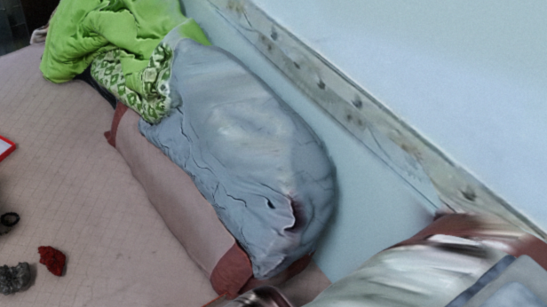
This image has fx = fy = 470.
<question>How far is the red scrunchie at <53, 258> from me, looking through this camera, in m?</question>
<answer>1.37</answer>
<question>Length of the gray blue quilted blanket at <210, 123>, in m?</question>
<answer>0.64</answer>
<question>In this picture, how far from the camera is the green quilt at <97, 28>, in m?</question>
<answer>1.63</answer>
